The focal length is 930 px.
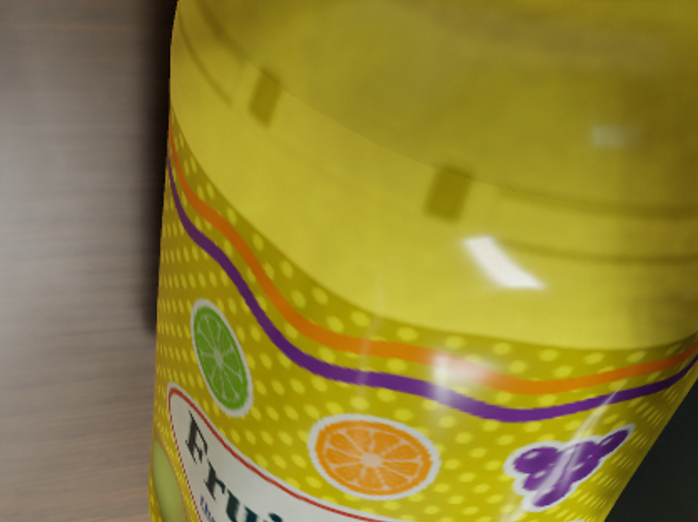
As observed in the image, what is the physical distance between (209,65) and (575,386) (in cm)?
3.6

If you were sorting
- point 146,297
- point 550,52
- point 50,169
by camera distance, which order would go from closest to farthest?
point 550,52 < point 50,169 < point 146,297

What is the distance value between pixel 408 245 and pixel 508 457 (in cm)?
2.4

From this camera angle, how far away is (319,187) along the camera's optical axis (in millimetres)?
64

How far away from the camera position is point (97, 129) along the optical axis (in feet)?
0.36

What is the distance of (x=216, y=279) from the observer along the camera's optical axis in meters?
0.08

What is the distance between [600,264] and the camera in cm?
6.2

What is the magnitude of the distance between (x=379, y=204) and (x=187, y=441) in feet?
0.15

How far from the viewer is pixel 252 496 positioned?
0.287 ft

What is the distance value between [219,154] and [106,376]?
78 millimetres

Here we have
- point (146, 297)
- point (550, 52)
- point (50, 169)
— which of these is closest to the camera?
point (550, 52)

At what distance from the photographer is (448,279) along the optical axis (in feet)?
0.21

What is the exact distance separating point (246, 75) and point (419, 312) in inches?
0.81

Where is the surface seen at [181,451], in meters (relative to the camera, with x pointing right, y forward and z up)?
(-0.018, 0.100, -0.020)

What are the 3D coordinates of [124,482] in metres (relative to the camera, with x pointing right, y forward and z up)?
(-0.038, 0.160, -0.038)

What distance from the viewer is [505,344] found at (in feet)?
0.22

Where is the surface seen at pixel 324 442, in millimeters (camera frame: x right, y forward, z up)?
(-2, 78, -15)

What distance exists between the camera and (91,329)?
131 millimetres

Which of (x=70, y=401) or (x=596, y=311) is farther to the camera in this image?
(x=70, y=401)

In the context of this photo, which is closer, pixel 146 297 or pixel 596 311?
pixel 596 311

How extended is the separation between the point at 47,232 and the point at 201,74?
2.15 inches

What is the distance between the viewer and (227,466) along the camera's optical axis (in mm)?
88
